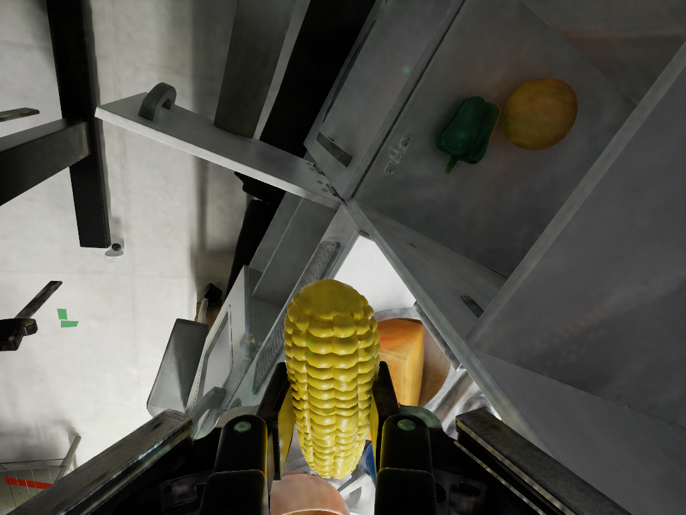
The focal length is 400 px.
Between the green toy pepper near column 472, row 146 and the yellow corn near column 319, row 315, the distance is 31.5 centimetres.
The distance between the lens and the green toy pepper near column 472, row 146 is 37.6 centimetres.
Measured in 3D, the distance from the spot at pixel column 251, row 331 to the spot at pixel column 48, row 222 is 90.4 centimetres.
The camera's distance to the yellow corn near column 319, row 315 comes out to 11.6 centimetres.
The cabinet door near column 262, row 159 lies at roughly 44.3 centimetres from the camera.
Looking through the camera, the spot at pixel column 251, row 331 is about 56.4 centimetres away.
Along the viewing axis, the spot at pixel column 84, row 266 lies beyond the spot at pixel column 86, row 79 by 28.0 centimetres.
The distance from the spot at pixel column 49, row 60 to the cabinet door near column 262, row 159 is 87.0 centimetres.
